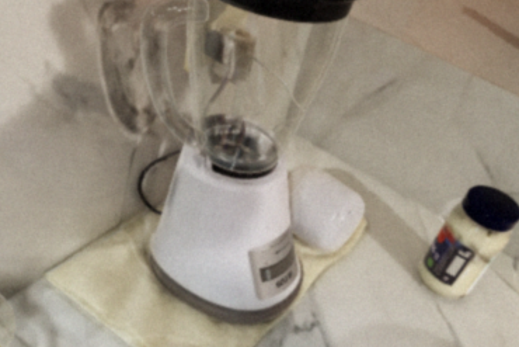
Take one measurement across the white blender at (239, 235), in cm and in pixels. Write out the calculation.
Physical size ≈ 15.5 cm
Edges: (156, 228), (292, 241)
Apparent size = √((292 − 156)² + (241 − 228)²) = 137 px
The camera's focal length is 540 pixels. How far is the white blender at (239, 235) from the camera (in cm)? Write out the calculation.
Distance from the camera = focal length × physical size / apparent size = 540 × 15.5 / 137 = 61.1 cm
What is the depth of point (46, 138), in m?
0.495
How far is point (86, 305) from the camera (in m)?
0.580
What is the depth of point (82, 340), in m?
0.556
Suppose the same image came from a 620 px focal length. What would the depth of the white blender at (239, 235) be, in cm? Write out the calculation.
Distance from the camera = focal length × physical size / apparent size = 620 × 15.5 / 137 = 70.1 cm
